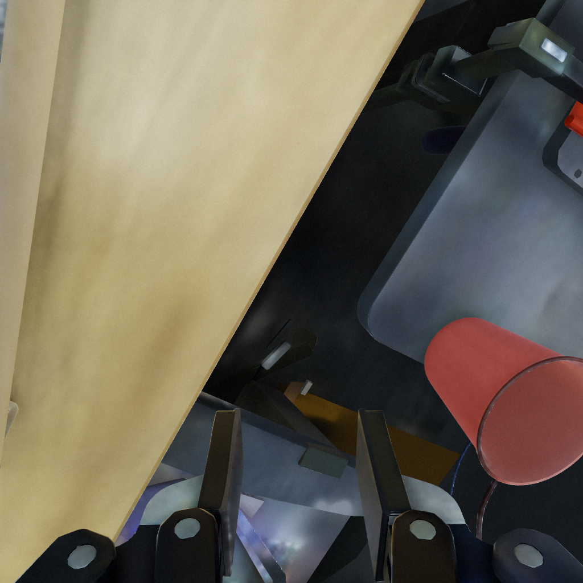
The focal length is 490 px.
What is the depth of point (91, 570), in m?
0.089
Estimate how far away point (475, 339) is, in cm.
29.5
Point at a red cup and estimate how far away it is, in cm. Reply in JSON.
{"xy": [516, 440], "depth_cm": 30.0}
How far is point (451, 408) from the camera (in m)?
0.295
